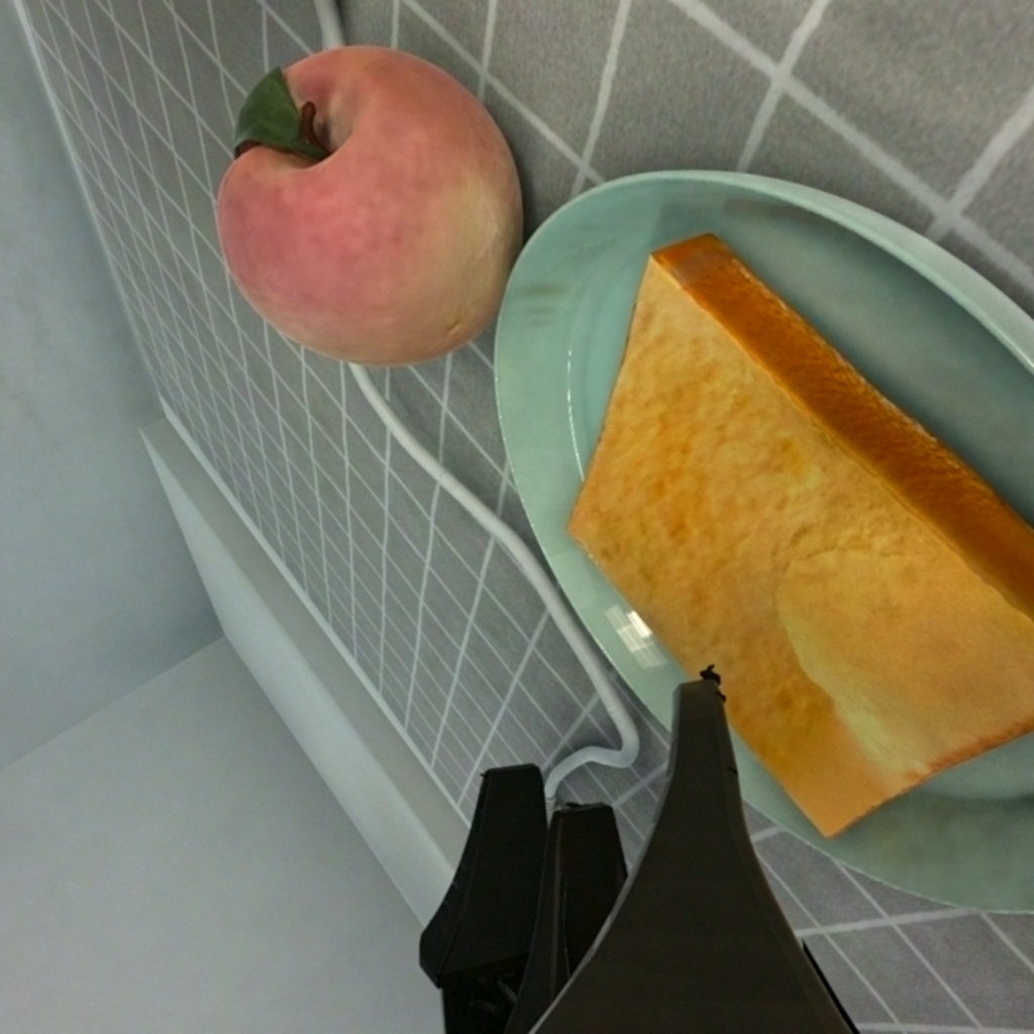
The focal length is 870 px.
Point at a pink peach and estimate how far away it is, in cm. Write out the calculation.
Location: (335, 239)
Edge pixels: (337, 360), (408, 53)
Size in pixels = √((408 - 337)² + (360 - 53)²) = 315 px
Actual size ≈ 7.2 cm
Depth = focal length × actual size / size in pixels = 870 × 7.2 / 315 = 19.9 cm
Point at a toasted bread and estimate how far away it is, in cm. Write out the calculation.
Location: (864, 605)
Edge pixels: (628, 330), (987, 752)
Size in pixels = √((987 - 628)² + (752 - 330)²) = 554 px
Actual size ≈ 11.0 cm
Depth = focal length × actual size / size in pixels = 870 × 11.0 / 554 = 17.3 cm
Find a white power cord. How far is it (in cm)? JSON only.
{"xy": [372, 387], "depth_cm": 34.2}
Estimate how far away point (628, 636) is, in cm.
28.7
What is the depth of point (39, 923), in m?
1.190
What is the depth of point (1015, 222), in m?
0.136
